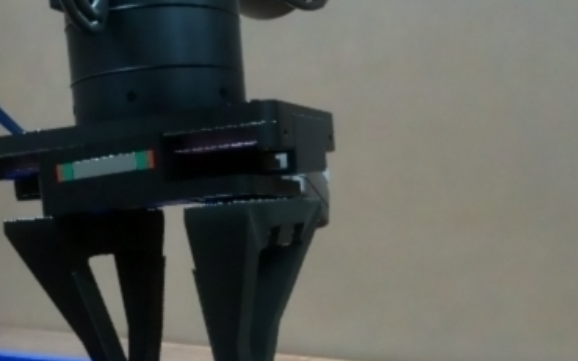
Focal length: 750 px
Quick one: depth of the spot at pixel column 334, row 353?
about 61.0cm

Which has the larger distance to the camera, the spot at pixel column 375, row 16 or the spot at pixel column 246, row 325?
the spot at pixel column 375, row 16

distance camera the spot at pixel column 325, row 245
about 61.2cm

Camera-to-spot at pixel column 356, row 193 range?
about 60.0cm

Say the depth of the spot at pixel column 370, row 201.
about 59.6cm

